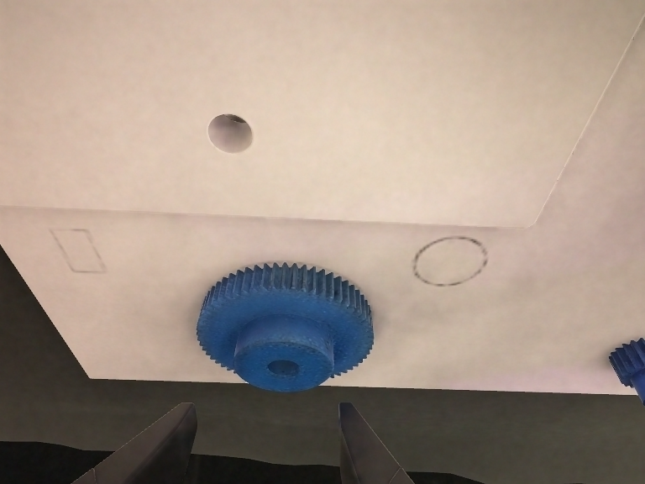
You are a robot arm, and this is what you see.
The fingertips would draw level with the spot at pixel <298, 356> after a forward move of 1 cm.
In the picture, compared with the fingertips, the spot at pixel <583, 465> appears lower.
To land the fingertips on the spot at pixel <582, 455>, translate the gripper 18 cm to the right, 13 cm down and 9 cm forward.
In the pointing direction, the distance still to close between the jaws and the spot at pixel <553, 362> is 4 cm.
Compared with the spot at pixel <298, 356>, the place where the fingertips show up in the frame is lower.
